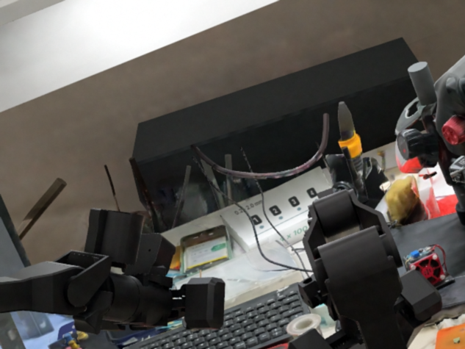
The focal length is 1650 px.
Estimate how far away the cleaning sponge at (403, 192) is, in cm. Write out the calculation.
Physical span ≈ 7.1 cm
Edge pixels: (390, 216), (413, 175)
Apparent span = √((413 - 390)² + (216 - 175)²) = 47 px
Distance from the camera = focal length · physical span / apparent span = 1650 · 7.1 / 47 = 249.3 cm
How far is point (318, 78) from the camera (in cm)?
295.4
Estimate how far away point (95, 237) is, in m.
1.938
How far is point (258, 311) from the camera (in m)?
2.352
